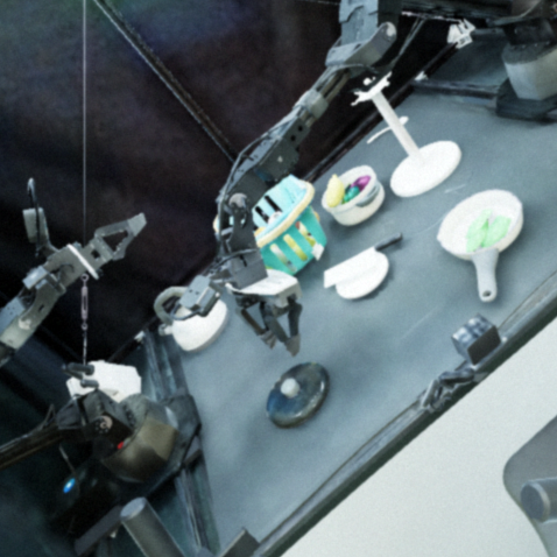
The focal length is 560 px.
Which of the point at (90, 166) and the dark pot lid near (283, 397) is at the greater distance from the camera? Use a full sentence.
Looking at the point at (90, 166) and the dark pot lid near (283, 397), the one further back is the point at (90, 166).
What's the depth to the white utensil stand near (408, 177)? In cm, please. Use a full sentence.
The camera is separated from the white utensil stand near (408, 177) by 105 cm.
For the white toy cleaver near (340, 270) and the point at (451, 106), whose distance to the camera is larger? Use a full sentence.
Between the point at (451, 106) and the white toy cleaver near (340, 270), the one that lies farther from the camera is the point at (451, 106).
